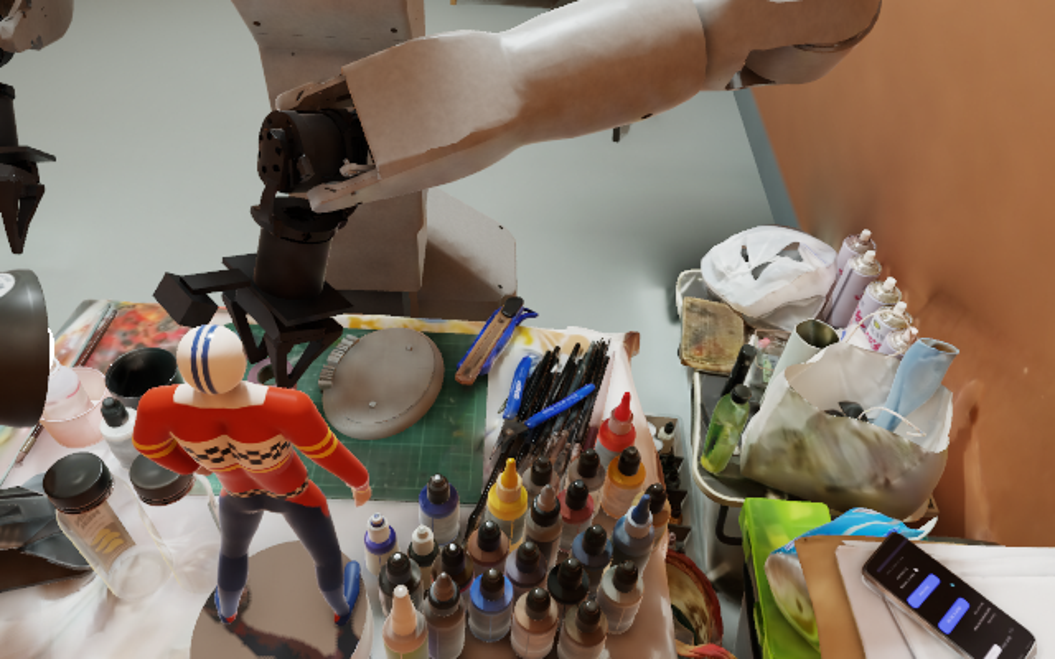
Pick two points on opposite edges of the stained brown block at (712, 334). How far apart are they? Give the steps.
True size ≈ 12.8 cm
Edges: (680, 333), (743, 336)
Size in pixels = √((743 − 680)² + (336 − 333)²) = 63 px
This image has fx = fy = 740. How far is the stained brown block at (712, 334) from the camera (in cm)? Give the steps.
Distance from the camera = focal length × true size ÷ size in pixels = 740 × 12.8 ÷ 63 = 150.3 cm
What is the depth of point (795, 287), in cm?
145.4
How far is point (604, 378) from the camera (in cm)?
80.8
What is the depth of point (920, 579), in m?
0.807
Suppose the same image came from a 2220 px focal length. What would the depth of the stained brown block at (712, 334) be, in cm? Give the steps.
Distance from the camera = focal length × true size ÷ size in pixels = 2220 × 12.8 ÷ 63 = 451.0 cm
